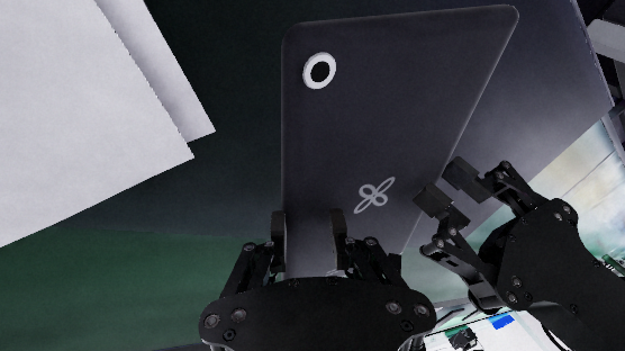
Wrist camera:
[INFO] the spot at pixel (x=2, y=341) left-right relation to gripper: left
